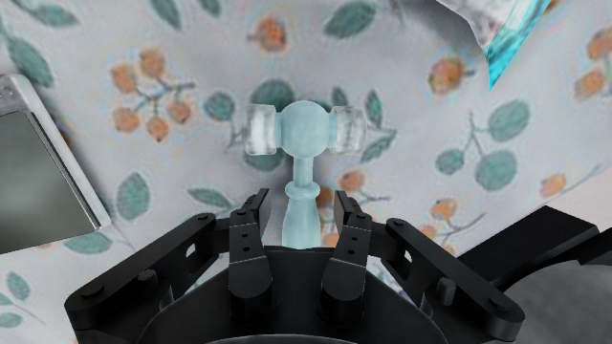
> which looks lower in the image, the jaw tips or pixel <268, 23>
the jaw tips
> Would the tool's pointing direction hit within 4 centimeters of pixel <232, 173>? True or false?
false
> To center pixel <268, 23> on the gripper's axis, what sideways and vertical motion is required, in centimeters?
left by 2.3 centimeters, then up by 12.3 centimeters
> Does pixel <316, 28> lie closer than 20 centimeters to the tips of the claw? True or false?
true
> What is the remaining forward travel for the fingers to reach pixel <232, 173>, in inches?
0.8 inches
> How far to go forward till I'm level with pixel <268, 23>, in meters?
0.020 meters
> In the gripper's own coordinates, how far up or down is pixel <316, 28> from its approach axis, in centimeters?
up by 12.0 centimeters
